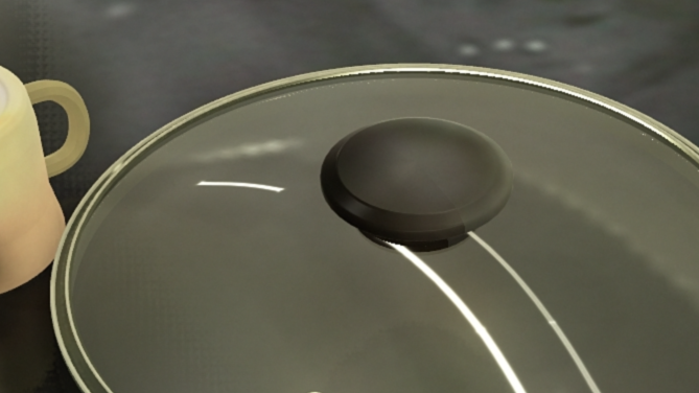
The distance separating the point at [20, 121] and the large glass lid near [531, 325] is roughly 17.7 cm.
The distance from the camera to the large glass lid near [531, 325] comes out to 77.4 cm.
Along the camera's viewing axis, the point at [430, 147] is 80.5 cm out.
The point at [342, 205] is at a depth of 78.7 cm.
The direct distance between the point at [430, 147] and the point at [410, 143] works out to 0.7 cm.
The z-distance from the camera to the point at [409, 228] is 77.8 cm.
The distance from the camera to the point at [48, 257] is 84.1 cm.
Judging by eye, the point at [360, 138] is 81.1 cm from the camera.
